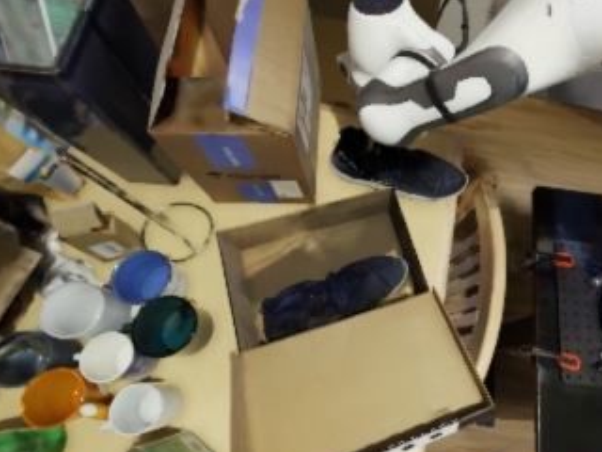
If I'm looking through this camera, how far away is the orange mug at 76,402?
794 millimetres
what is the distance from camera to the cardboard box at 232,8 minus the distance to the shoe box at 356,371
246 millimetres
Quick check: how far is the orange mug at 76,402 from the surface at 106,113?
496 millimetres
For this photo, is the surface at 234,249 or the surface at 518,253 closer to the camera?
The surface at 234,249
